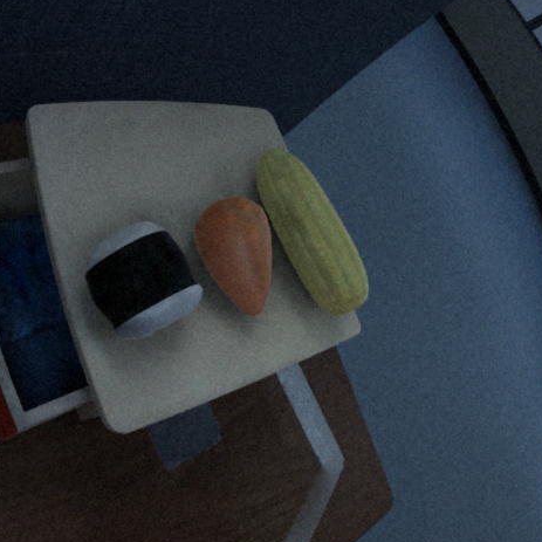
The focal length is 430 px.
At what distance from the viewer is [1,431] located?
133 mm

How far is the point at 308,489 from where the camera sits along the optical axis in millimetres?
297

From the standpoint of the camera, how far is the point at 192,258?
191 millimetres

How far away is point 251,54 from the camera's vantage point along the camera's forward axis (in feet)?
1.038

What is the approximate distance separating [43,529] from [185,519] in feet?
0.300

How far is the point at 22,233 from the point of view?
199mm

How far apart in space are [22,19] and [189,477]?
297 mm

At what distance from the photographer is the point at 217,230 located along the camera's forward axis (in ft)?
0.561

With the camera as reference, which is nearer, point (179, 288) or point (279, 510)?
point (179, 288)

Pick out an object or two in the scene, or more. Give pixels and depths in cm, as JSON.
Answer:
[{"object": "yellow corn", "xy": [328, 271], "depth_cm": 19.9}, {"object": "drawer", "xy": [12, 200], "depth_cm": 19.2}, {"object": "orange carrot", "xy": [226, 226], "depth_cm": 17.0}]

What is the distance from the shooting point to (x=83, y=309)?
0.506 feet

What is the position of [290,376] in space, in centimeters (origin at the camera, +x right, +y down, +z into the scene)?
(1.5, 8.2, 32.6)

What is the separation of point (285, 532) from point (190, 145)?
0.266 meters

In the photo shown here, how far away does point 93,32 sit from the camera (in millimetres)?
226

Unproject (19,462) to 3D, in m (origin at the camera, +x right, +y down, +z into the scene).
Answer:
(-0.144, 0.104, 0.196)

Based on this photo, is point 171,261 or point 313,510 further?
point 313,510

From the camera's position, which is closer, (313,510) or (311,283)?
(311,283)

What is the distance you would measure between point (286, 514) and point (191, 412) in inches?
4.19
